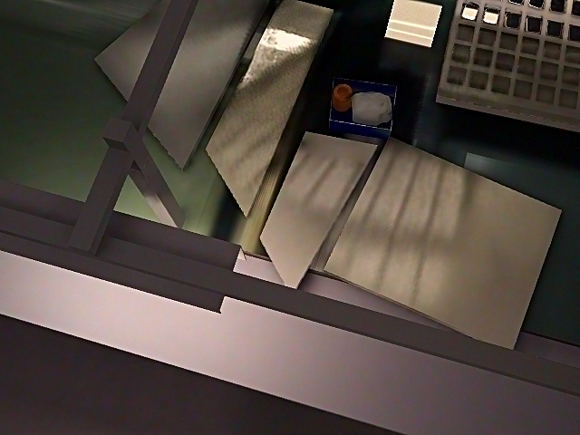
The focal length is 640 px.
What's the camera's distance to the flat pale panel at (291, 237)? Answer: 153 centimetres.
Find the depth of the crumpled white wipes at (377, 105). Answer: 160 centimetres.
In this image, which is closer: the tray at (521, 86) or point (20, 227)? Answer: Point (20, 227).
